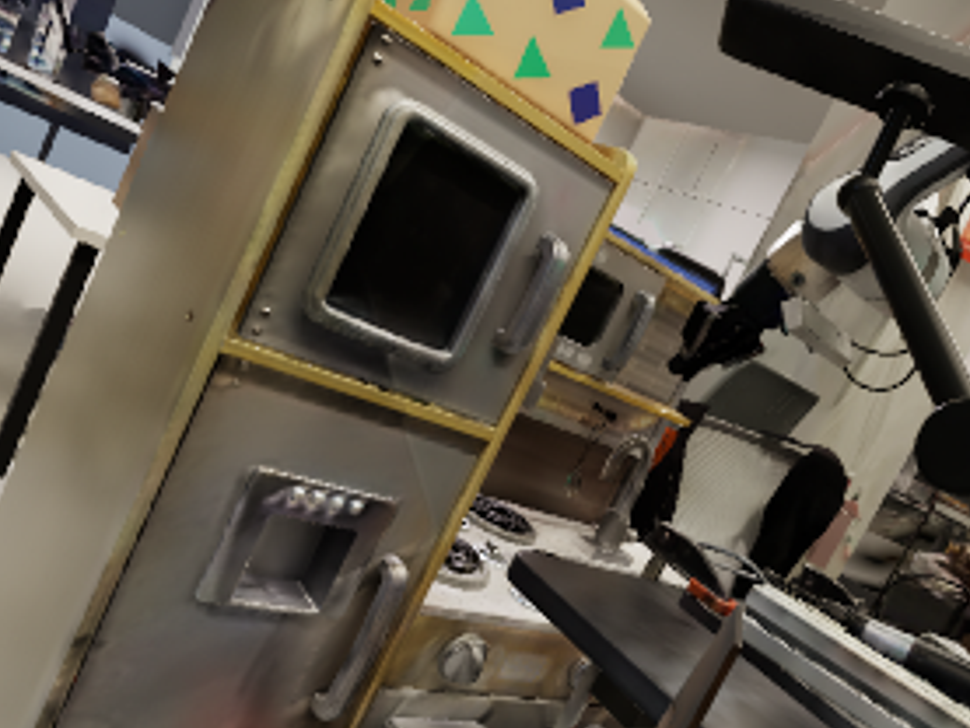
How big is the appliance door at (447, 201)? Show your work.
Real size ~ 23.9 cm
Opposite edges: (368, 381), (492, 101)
Size in the image = sqrt((492 - 368)**2 + (381 - 101)**2) = 306 px
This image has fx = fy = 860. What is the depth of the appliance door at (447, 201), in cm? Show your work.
Distance from the camera = focal length * real size / size in the image = 860 * 23.9 / 306 = 67.2 cm
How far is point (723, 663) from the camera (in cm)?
35.3
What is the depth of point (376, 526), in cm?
75.5
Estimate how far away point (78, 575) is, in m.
0.669
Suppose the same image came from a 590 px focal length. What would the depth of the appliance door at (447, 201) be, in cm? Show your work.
Distance from the camera = focal length * real size / size in the image = 590 * 23.9 / 306 = 46.1 cm
